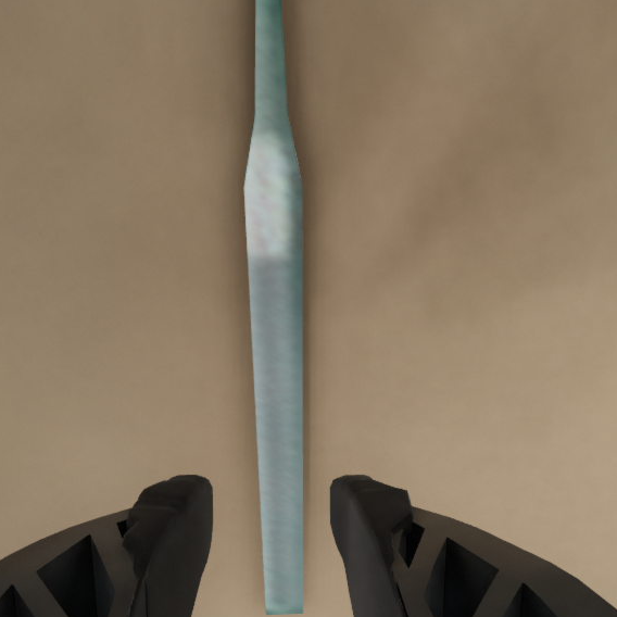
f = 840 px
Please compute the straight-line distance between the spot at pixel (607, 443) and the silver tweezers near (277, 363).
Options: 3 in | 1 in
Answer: 3 in
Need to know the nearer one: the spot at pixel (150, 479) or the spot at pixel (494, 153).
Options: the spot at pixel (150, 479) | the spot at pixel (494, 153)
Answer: the spot at pixel (494, 153)
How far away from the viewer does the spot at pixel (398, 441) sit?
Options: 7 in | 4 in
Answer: 7 in
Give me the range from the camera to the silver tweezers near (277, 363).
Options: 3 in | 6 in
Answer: 6 in
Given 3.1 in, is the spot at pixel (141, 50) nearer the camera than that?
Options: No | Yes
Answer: No
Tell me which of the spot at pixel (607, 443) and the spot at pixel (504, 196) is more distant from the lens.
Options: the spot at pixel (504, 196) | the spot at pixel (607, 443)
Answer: the spot at pixel (607, 443)
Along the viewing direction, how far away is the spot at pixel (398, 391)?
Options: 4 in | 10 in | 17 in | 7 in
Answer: 7 in
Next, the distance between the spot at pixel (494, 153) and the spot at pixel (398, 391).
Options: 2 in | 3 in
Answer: 2 in
